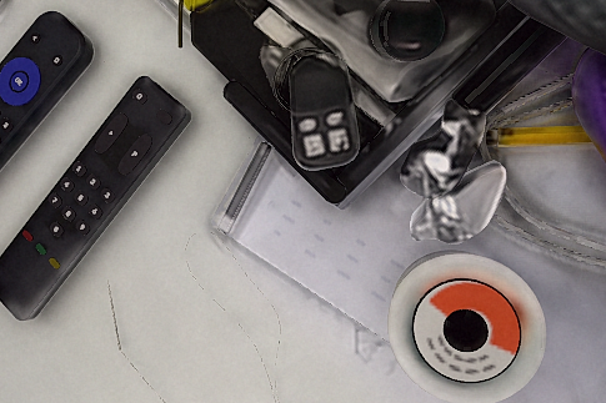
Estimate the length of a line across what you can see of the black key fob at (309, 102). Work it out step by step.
Actual size ~ 2.9 cm
Endpoints: (286, 111), (351, 88)
Size in the image = sqrt((351 - 286)**2 + (111 - 88)**2) = 69 px
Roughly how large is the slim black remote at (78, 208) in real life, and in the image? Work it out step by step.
Actual size ~ 14.1 cm
Endpoints: (3, 305), (169, 92)
Size in the image = sqrt((169 - 3)**2 + (305 - 92)**2) = 270 px
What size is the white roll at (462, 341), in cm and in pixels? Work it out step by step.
Actual size ~ 4.2 cm
Endpoints: (446, 401), (487, 258)
Size in the image = sqrt((487 - 446)**2 + (401 - 258)**2) = 149 px
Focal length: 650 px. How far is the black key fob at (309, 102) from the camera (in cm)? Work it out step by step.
Depth = focal length * actual size / size in the image = 650 * 2.9 / 69 = 27.3 cm
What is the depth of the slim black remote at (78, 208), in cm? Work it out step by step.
Depth = focal length * actual size / size in the image = 650 * 14.1 / 270 = 33.9 cm
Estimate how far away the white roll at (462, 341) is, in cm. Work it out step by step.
Depth = focal length * actual size / size in the image = 650 * 4.2 / 149 = 18.3 cm
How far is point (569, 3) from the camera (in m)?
0.194
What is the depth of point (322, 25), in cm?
28.1
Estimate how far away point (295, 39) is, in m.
0.292
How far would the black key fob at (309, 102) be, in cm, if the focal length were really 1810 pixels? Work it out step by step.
Depth = focal length * actual size / size in the image = 1810 * 2.9 / 69 = 76.1 cm
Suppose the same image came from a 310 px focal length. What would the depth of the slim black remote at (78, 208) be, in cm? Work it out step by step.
Depth = focal length * actual size / size in the image = 310 * 14.1 / 270 = 16.2 cm
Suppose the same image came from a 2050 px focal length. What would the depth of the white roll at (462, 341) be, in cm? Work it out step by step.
Depth = focal length * actual size / size in the image = 2050 * 4.2 / 149 = 57.8 cm
